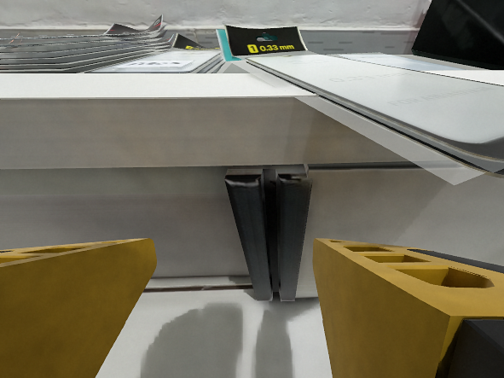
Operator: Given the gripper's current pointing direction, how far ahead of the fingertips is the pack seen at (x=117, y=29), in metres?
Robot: 0.244 m
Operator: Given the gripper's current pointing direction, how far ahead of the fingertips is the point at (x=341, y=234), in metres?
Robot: 0.043 m
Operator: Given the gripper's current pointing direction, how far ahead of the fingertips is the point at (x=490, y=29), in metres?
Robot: 0.119 m
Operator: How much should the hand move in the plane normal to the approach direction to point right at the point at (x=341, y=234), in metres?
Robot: right by 0.065 m and down by 0.016 m
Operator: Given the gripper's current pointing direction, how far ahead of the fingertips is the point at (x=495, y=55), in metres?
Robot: 0.109 m
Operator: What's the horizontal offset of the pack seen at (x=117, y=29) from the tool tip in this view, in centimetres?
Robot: left by 21.8 cm
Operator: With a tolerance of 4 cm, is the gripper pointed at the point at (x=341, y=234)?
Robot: nope
